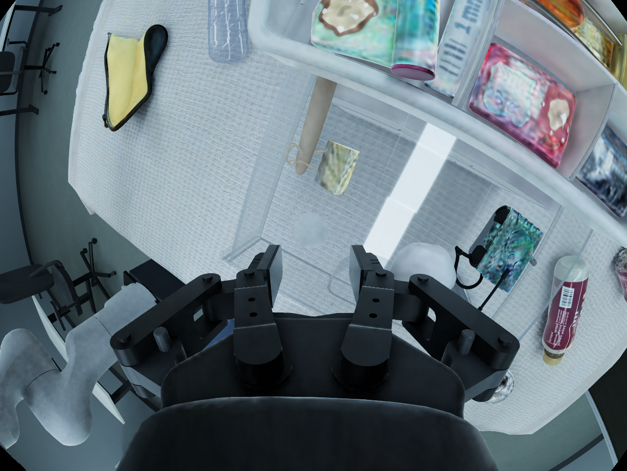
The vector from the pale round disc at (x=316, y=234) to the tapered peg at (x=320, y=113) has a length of 0.076 metres.
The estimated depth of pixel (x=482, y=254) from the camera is 0.149 metres.
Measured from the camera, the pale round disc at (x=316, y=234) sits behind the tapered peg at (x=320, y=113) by 0.025 metres.
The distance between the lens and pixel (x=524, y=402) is 0.324 metres.
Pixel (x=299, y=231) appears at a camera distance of 0.169 metres.
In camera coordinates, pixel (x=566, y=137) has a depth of 0.070 metres.
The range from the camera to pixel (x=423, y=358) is 0.064 metres.
